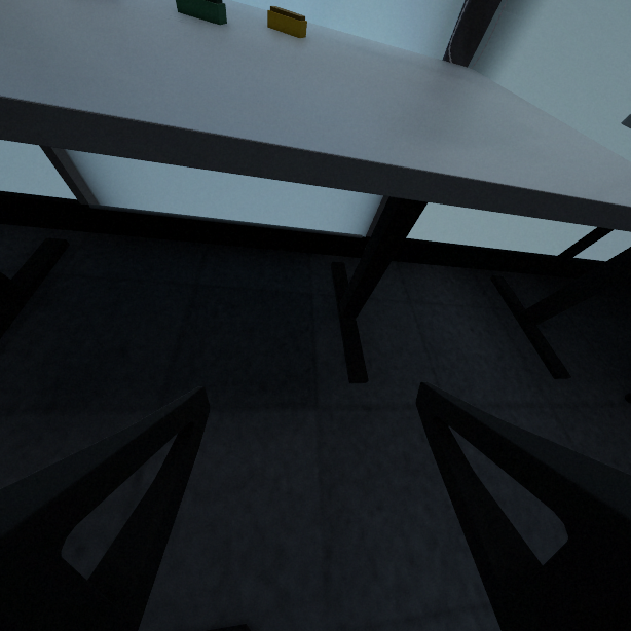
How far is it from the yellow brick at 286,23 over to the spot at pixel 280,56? about 18.6 cm
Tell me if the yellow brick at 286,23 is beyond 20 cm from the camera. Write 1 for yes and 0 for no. 1
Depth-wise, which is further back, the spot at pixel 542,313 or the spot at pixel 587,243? the spot at pixel 587,243
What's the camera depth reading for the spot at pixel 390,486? about 69.4 cm
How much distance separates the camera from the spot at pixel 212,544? about 55.4 cm
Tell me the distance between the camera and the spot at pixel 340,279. about 110.3 cm
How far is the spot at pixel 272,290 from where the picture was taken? about 102.6 cm
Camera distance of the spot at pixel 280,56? about 31.4 cm
